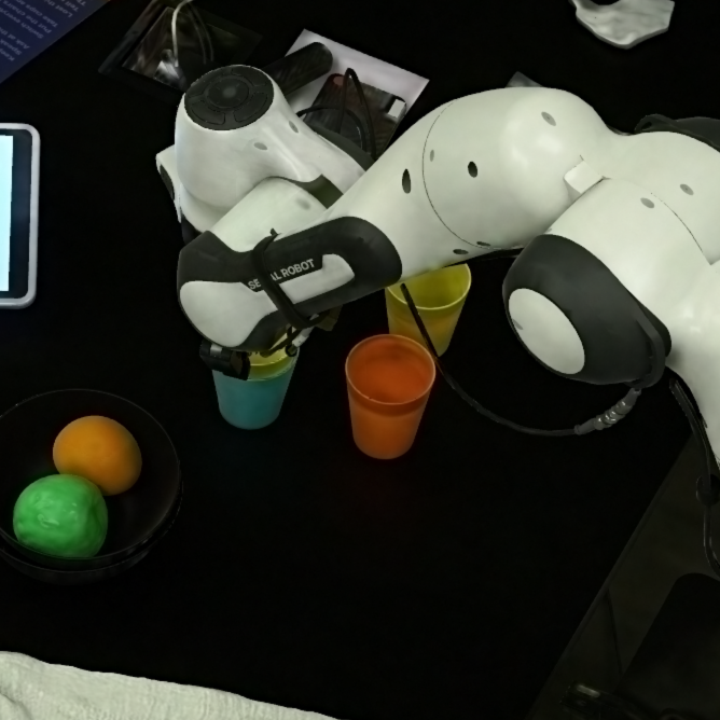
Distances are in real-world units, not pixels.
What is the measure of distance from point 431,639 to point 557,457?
0.755ft

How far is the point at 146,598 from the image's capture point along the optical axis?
2819 millimetres

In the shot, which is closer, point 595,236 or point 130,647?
point 595,236

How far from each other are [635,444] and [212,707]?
47.2 cm

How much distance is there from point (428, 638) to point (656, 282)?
0.699m

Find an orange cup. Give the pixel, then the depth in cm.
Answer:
(397, 381), 293.9 cm

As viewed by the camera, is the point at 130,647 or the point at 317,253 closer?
the point at 317,253

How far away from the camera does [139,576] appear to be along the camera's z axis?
2834 mm

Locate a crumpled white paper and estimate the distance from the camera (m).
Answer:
[642,19], 3.291 m

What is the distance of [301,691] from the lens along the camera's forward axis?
277.0cm

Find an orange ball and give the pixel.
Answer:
(114, 448)

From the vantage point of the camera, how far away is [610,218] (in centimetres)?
220.0

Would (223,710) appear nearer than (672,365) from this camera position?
No

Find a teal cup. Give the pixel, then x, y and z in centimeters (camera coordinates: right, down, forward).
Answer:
[249,411], at (-9.6, 4.4, 291.5)

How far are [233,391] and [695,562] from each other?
1.050 metres

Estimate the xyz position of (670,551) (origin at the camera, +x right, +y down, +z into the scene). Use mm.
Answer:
(352, 217, 3808)

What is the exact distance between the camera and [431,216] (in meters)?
2.328

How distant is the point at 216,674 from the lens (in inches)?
109.26

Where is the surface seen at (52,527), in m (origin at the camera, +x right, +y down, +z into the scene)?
(-0.252, 0.137, 2.752)

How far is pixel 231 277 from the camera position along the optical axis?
2474 millimetres

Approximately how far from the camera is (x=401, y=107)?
319.2 centimetres
